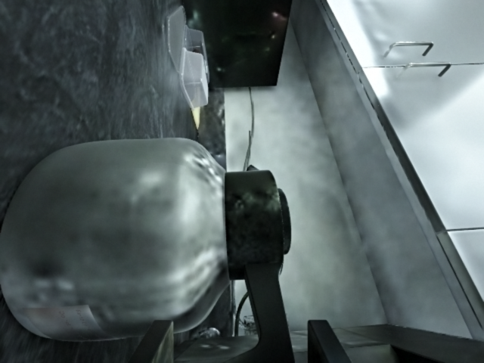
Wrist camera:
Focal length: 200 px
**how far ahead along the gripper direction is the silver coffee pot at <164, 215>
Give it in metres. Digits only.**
0.035

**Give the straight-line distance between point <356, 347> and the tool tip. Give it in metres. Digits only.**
0.312

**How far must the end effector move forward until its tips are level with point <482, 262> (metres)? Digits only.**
0.214

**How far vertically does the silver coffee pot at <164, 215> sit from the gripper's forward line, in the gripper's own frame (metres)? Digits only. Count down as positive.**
-0.044

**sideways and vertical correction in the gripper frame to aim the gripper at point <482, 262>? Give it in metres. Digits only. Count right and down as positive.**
[0.346, 0.051]

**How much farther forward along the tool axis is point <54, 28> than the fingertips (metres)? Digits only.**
0.075

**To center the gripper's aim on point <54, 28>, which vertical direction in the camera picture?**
up

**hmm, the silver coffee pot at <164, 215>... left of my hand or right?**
left

